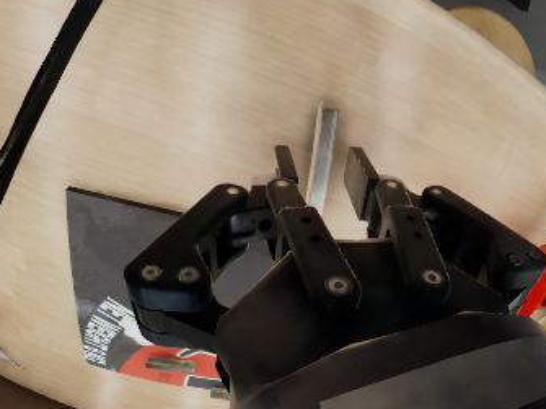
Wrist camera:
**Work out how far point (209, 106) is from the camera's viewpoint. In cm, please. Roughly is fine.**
17 cm

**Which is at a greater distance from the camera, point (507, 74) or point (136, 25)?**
Point (507, 74)

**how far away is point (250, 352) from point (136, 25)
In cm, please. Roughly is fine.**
15 cm

